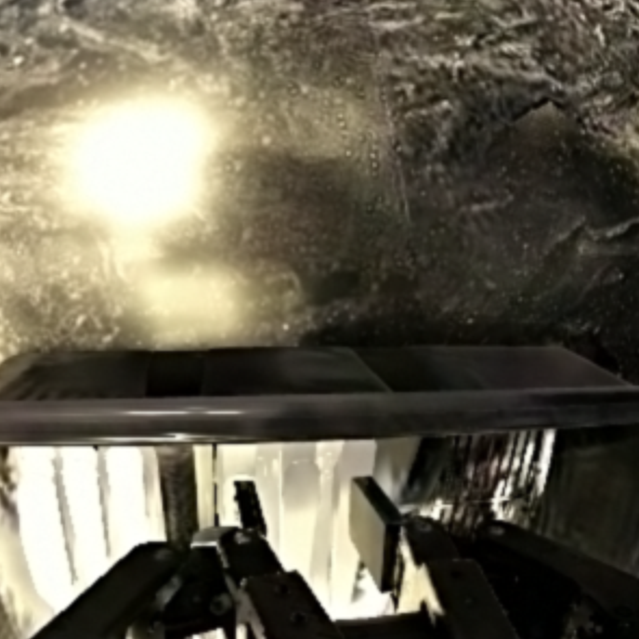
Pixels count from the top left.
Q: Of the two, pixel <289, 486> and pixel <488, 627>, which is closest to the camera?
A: Pixel <488, 627>.
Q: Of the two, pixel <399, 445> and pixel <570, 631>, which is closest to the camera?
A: Pixel <570, 631>.
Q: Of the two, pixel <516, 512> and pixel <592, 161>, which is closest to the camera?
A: Pixel <592, 161>.
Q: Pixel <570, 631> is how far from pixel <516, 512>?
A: Around 18.0 cm.
